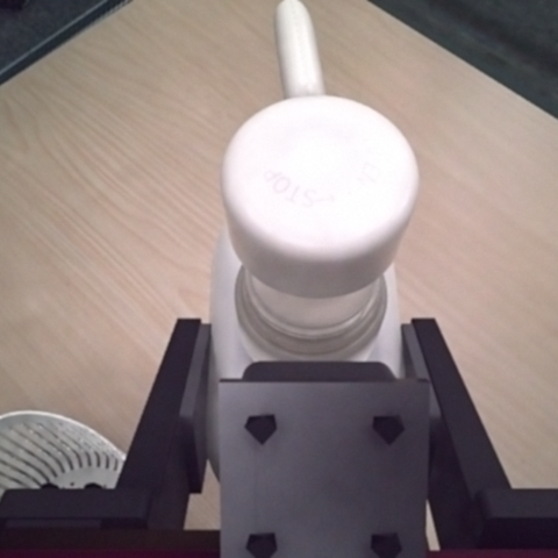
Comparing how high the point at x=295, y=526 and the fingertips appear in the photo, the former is lower.
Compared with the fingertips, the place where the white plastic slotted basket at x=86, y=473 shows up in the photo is lower.
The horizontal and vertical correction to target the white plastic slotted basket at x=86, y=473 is 0.14 m left and 0.21 m down.
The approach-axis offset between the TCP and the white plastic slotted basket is 0.14 m.
